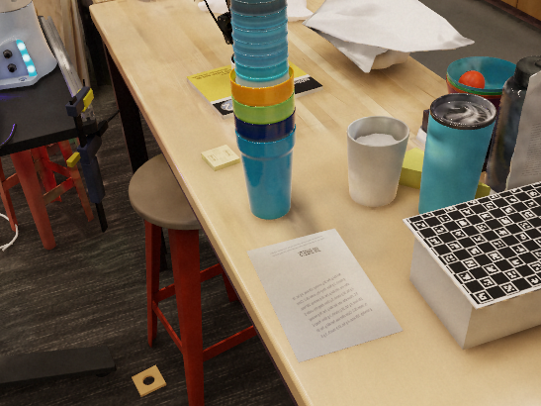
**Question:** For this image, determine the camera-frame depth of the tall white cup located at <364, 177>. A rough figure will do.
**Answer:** 0.94 m

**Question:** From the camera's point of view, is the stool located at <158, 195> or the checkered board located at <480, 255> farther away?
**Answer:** the stool

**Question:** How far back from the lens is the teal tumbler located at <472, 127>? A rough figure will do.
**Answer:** 0.82 m

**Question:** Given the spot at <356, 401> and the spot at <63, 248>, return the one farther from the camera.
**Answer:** the spot at <63, 248>

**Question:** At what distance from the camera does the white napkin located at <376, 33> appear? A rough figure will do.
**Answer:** 1.26 m

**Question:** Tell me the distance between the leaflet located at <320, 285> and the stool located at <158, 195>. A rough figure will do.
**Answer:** 0.80 m

